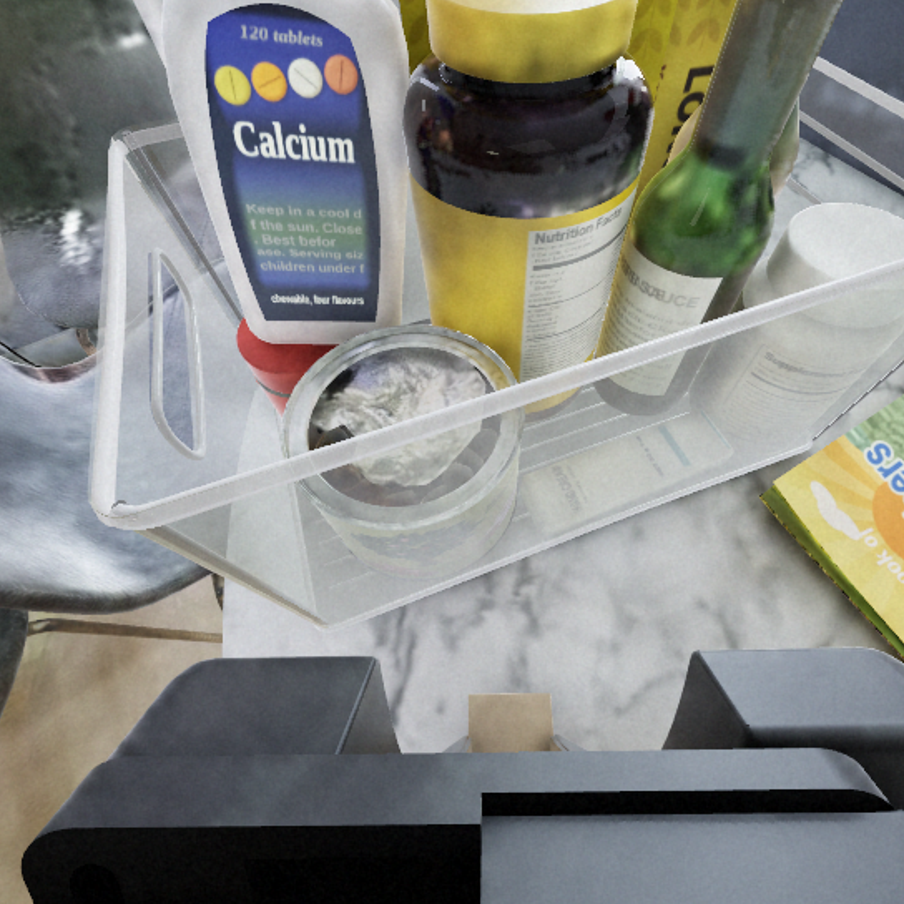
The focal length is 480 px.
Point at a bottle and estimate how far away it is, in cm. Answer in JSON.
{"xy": [298, 27], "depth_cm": 12.3}
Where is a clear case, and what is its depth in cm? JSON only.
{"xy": [790, 358], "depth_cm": 13.9}
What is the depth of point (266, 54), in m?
0.126
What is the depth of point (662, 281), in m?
0.173
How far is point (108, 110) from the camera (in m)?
0.885
